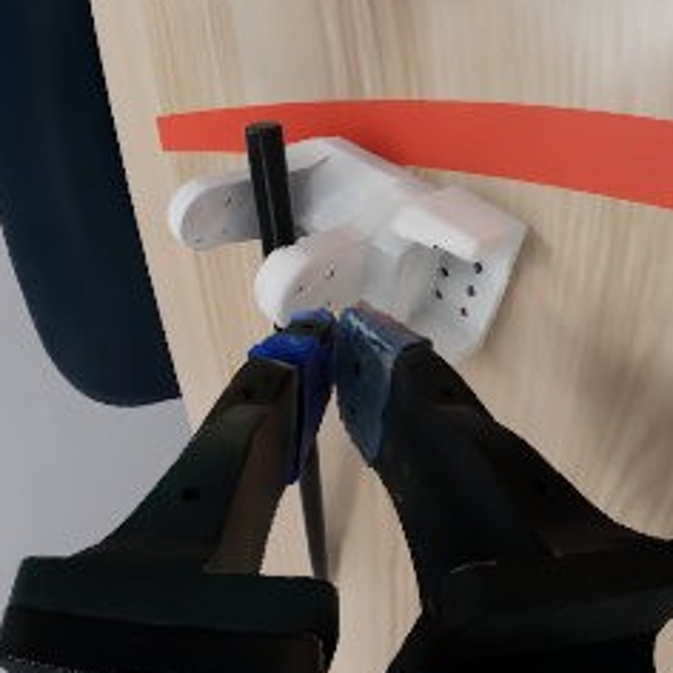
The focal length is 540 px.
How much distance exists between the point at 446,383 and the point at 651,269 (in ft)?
0.229

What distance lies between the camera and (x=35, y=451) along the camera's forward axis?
2.546ft

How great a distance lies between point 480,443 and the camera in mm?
67

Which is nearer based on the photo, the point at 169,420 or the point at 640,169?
the point at 640,169

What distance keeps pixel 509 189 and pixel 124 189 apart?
0.342 m

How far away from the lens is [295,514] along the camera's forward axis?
32.9 centimetres

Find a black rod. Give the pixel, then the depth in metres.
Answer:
(275, 183), 0.153 metres

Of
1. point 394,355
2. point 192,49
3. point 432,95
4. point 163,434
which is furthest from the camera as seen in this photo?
point 163,434

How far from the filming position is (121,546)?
46 millimetres

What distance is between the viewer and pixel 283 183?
15.5 centimetres

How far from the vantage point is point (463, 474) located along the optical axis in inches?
2.75

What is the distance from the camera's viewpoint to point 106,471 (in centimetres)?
82.2

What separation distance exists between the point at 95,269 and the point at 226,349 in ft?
0.557

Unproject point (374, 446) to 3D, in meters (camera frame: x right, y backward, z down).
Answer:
(0.008, -0.104, 0.021)

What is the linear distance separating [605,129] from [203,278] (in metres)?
0.230

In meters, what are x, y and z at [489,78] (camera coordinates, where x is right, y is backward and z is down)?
(0.041, -0.127, -0.066)

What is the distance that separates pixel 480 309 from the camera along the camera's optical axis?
0.155 meters

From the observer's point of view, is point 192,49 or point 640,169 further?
point 192,49
